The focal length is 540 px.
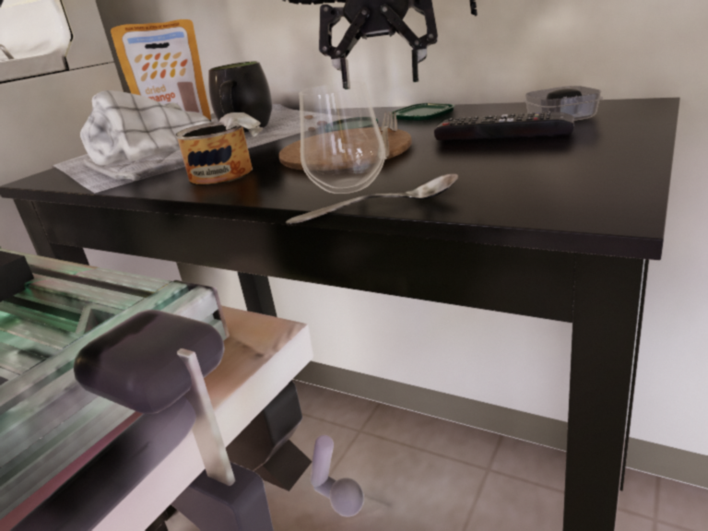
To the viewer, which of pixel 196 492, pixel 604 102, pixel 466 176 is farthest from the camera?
pixel 604 102

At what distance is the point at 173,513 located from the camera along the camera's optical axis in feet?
3.79

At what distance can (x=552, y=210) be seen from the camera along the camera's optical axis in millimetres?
471

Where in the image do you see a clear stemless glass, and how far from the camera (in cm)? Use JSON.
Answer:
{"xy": [326, 113], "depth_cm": 53.1}

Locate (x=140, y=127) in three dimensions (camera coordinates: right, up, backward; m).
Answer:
(-0.324, 0.209, -0.822)

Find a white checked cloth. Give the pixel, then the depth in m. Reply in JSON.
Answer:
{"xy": [155, 131], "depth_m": 0.832}

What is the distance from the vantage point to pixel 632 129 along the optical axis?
2.168ft

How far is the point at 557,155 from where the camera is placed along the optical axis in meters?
0.61

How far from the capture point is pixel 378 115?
3.087 ft

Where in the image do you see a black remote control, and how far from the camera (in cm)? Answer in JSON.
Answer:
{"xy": [561, 124], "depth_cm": 66.3}

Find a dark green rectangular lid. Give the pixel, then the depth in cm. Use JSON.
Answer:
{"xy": [429, 112], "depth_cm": 89.6}

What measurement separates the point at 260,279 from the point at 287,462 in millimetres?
952

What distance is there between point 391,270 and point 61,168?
636 mm

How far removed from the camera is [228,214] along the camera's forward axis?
0.61 m

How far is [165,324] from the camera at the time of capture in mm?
284

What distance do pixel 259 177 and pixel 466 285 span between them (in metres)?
0.32

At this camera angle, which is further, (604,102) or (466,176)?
(604,102)

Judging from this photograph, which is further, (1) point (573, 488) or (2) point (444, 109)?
(2) point (444, 109)

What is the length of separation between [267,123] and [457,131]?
0.40 meters

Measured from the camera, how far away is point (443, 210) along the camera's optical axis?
504mm

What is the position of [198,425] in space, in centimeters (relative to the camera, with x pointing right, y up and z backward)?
(-8.2, -8.4, -28.4)

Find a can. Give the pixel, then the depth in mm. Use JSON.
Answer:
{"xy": [230, 155], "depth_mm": 677}
